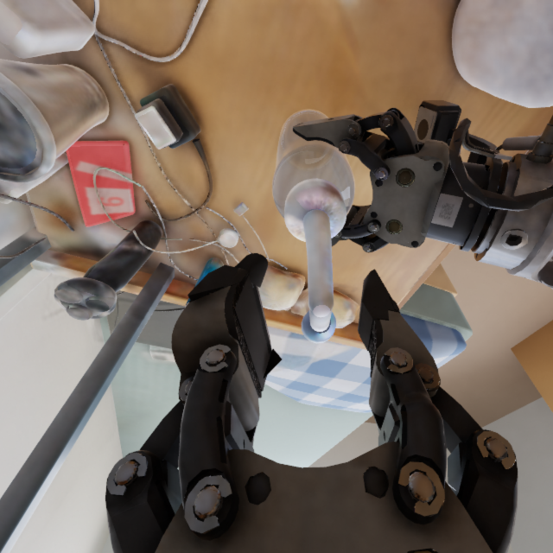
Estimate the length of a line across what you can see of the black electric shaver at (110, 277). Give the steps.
Actual size ~ 13.3 cm
Opposite edges: (67, 312), (160, 239)
Size in pixels = sqrt((160 - 67)**2 + (312 - 239)**2) = 118 px
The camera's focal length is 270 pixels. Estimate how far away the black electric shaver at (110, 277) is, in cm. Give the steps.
Distance from the camera = focal length * actual size / size in pixels = 270 * 13.3 / 118 = 30.4 cm
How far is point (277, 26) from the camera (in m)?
0.253
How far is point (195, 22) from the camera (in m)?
0.243
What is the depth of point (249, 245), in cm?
41.3
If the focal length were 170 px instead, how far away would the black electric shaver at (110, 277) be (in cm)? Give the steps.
Distance from the camera = focal length * actual size / size in pixels = 170 * 13.3 / 118 = 19.2 cm
